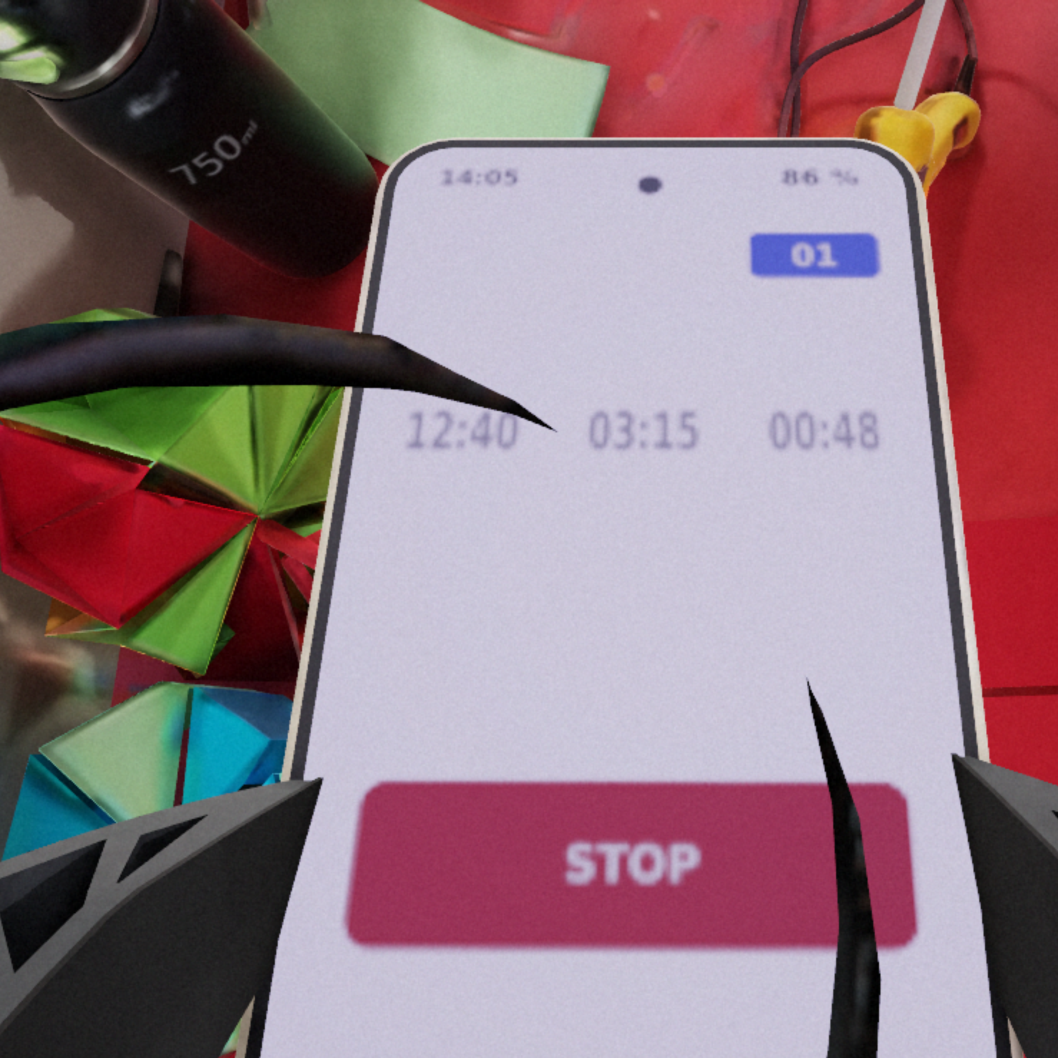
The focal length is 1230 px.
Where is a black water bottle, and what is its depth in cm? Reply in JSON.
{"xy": [295, 188], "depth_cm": 56.3}
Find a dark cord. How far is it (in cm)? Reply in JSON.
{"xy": [795, 102], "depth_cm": 59.0}
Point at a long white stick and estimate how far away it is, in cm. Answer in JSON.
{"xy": [934, 16], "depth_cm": 47.7}
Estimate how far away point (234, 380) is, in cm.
1.8
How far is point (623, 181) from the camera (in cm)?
17.7
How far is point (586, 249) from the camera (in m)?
0.171
